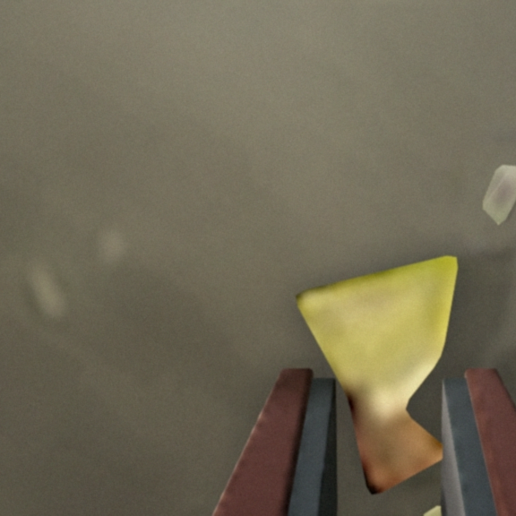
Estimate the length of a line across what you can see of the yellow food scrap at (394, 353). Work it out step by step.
Real size ≈ 2.7 cm
Edges: (375, 273), (422, 470)
Size in the image = √((422 − 375)² + (470 − 273)²) = 203 px
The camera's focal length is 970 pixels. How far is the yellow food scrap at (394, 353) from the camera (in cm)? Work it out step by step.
Distance from the camera = focal length × real size ÷ size in the image = 970 × 2.7 ÷ 203 = 12.9 cm
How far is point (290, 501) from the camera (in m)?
0.095
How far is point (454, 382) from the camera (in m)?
0.125
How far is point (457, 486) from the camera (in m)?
0.102
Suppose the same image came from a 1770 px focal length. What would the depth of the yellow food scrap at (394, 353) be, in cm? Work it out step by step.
Distance from the camera = focal length × real size ÷ size in the image = 1770 × 2.7 ÷ 203 = 23.5 cm
